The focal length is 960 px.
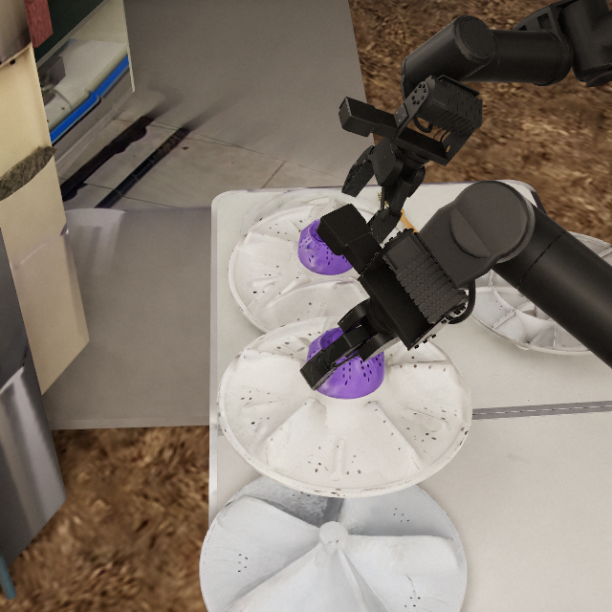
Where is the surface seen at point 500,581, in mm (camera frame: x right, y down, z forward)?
(225, 319, 1112)

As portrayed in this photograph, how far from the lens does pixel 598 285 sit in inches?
34.79

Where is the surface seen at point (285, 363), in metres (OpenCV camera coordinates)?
(-0.026, 0.072, 1.199)

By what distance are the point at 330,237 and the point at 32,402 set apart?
3.448ft

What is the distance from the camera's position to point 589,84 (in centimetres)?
145.5

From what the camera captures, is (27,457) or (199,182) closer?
(27,457)

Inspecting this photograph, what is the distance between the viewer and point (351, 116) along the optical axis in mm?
1271

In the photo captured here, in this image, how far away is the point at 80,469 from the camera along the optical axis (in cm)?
218.0

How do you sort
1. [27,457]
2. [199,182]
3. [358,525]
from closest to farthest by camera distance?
[358,525], [27,457], [199,182]

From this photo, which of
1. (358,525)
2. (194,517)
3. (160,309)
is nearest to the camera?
(358,525)

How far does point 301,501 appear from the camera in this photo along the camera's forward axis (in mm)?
1192

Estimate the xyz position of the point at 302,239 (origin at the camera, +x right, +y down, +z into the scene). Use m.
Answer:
(-0.005, -0.102, 1.470)

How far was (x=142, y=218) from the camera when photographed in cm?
292.6

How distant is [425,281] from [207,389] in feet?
4.729

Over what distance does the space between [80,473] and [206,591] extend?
115.4 cm

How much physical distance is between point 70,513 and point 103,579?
19.8 cm

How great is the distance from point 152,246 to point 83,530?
100.4 centimetres

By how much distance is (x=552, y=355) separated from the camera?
55.96 inches

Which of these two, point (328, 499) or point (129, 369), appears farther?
point (129, 369)

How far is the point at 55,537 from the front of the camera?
2.031 m

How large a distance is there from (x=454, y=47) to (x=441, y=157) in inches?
5.92

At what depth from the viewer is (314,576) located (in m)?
1.083

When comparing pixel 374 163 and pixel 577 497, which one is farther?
pixel 374 163
